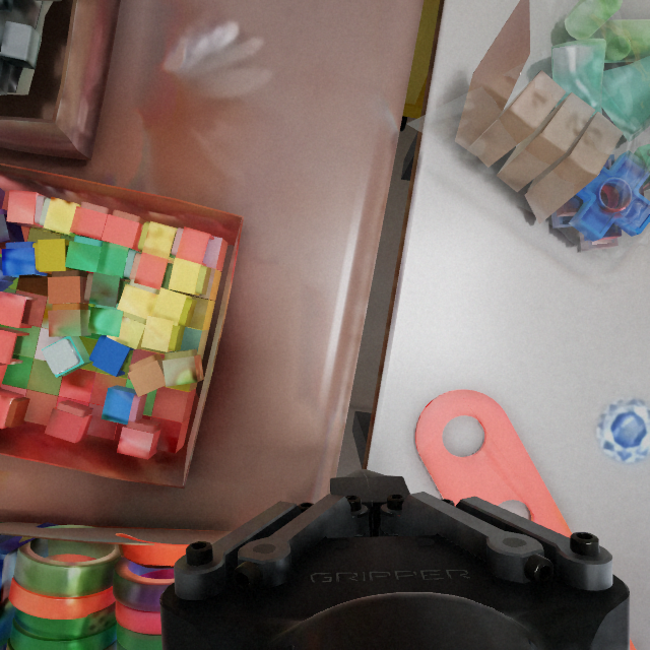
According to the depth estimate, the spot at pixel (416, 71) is 32.0 in from the camera.
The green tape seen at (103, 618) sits 10.4 in from the camera.
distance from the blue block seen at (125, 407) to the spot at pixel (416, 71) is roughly 27.9 in
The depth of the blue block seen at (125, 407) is 10.6 in.
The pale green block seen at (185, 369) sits 10.6 in from the camera.
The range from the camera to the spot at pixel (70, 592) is 10.0 in.
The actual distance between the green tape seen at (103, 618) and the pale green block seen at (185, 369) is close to 4.7 in.
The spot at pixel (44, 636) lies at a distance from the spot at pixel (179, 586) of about 7.5 in.
